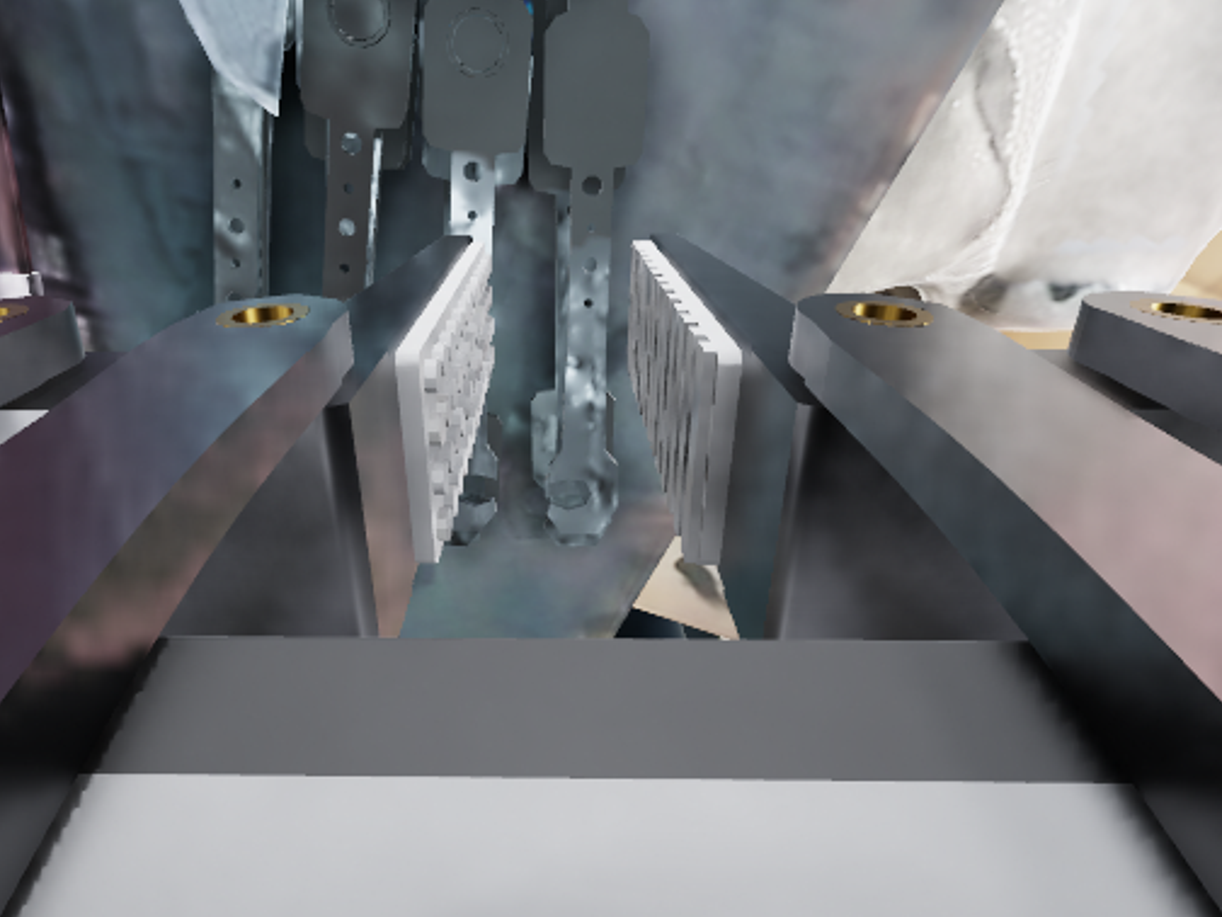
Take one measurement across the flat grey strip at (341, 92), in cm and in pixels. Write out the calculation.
Physical span ≈ 2.9 cm
Edges: (300, 91), (409, 95)
Span in the image = sqrt((409 - 300)^2 + (95 - 91)^2) = 109 px
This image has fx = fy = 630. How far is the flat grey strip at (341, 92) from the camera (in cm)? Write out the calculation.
Depth = focal length * physical span / span in the image = 630 * 2.9 / 109 = 16.8 cm
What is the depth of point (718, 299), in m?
0.064
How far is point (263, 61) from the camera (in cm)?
15.7
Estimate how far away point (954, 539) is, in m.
0.026
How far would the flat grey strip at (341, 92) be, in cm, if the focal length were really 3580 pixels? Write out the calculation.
Depth = focal length * physical span / span in the image = 3580 * 2.9 / 109 = 95.2 cm
